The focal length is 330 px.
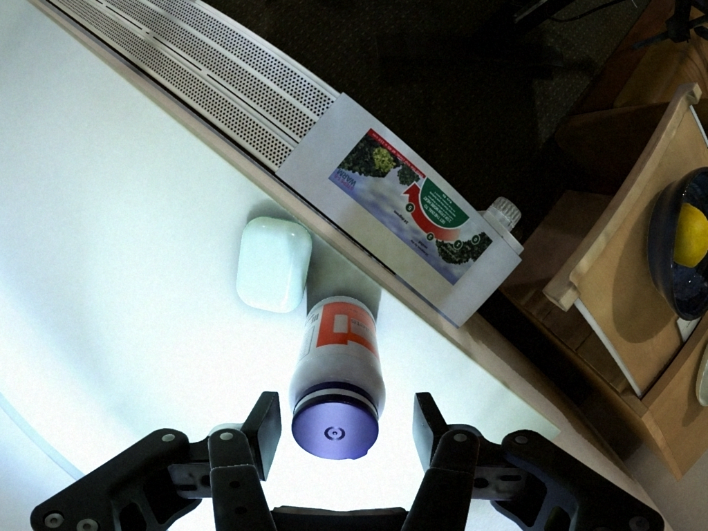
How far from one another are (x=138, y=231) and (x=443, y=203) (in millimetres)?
314

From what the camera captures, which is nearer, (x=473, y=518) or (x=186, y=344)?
(x=186, y=344)

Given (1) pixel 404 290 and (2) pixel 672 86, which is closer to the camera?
(1) pixel 404 290

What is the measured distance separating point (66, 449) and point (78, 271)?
309mm

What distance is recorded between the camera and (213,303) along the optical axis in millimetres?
227

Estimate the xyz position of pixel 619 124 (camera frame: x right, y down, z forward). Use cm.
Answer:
(62.6, -33.3, 55.7)

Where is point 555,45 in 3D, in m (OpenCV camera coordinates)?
(0.697, -0.759, 0.825)

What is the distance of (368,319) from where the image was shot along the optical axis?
0.678ft

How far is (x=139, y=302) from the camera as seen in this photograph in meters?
0.23

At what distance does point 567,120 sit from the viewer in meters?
0.81

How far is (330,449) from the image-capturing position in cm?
13.3

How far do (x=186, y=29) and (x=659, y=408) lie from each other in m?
0.88

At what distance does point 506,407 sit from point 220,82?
45.9 centimetres

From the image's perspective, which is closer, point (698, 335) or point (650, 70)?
point (698, 335)

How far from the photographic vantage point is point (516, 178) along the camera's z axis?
953mm

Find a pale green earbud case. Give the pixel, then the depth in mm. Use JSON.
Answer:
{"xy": [281, 259], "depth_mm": 196}

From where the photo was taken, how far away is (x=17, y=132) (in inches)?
7.12

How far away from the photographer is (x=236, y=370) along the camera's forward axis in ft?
0.80
